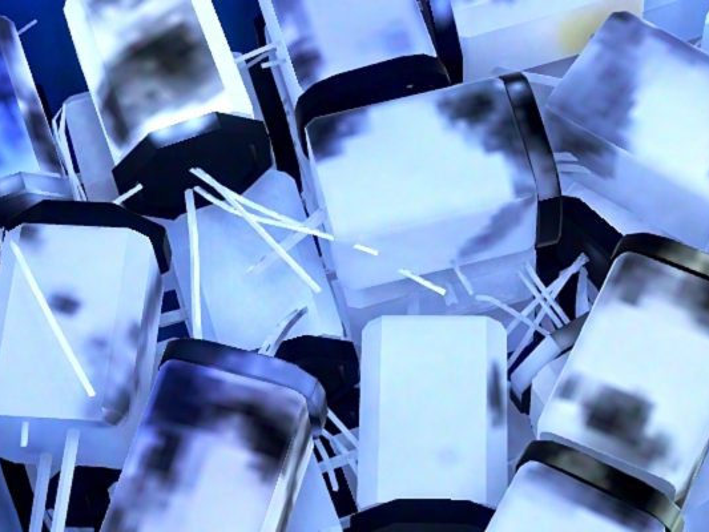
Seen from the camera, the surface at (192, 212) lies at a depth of 40.0 centimeters.
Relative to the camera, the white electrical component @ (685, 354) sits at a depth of 36.3 centimeters.
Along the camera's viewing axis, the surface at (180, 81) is 39.4 centimeters out.
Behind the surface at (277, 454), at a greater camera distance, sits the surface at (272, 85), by 6.0 centimeters.
